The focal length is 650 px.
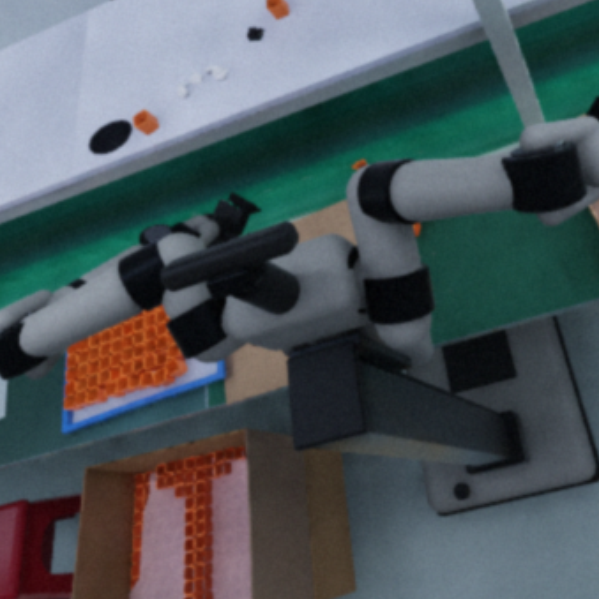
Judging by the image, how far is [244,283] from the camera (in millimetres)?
811

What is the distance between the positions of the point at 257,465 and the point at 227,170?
2.515ft

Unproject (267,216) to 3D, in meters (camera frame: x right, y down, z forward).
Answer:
(-0.074, -0.222, 1.685)

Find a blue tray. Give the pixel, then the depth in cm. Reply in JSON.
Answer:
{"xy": [98, 412], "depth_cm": 176.1}

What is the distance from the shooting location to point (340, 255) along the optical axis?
2.981 ft

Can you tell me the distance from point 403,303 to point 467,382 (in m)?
1.111

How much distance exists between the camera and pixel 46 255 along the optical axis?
2.038m

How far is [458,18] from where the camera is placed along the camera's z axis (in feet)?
3.304

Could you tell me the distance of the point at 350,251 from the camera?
92.1 cm

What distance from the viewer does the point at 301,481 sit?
2.004m

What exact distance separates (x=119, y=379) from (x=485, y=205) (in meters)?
1.200

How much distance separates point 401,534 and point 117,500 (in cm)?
82.5

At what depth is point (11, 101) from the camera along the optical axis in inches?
60.65

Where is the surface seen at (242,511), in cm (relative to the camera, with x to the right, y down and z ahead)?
(-12.8, 54.8, 199.1)

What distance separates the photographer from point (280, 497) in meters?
1.889
